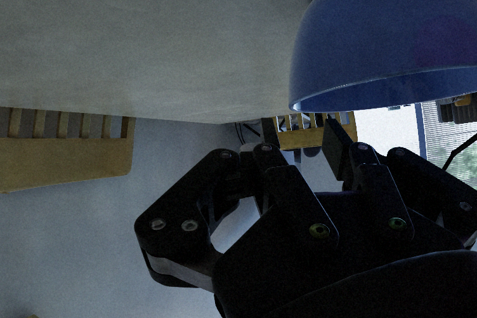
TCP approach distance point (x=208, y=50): 11 cm
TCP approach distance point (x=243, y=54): 13 cm
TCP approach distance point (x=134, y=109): 33 cm
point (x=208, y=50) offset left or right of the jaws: Left 7 cm
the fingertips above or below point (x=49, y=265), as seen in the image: Above
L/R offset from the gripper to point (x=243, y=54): Left 4 cm
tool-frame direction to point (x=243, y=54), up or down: Up
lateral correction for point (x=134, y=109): Left
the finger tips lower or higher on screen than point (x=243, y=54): Lower
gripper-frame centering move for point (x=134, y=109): Left 25 cm, then down 11 cm
